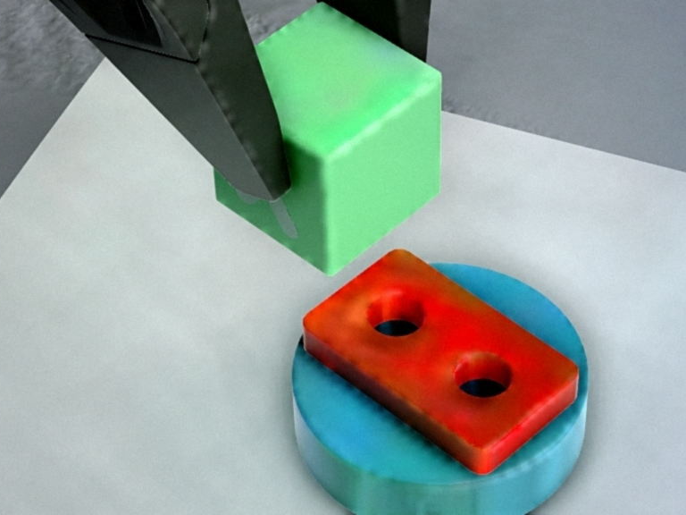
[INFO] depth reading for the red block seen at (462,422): 37.4 cm
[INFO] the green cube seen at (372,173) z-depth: 35.7 cm
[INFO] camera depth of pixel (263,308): 42.2 cm
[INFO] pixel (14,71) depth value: 47.1 cm
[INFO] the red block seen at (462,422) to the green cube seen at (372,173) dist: 4.6 cm
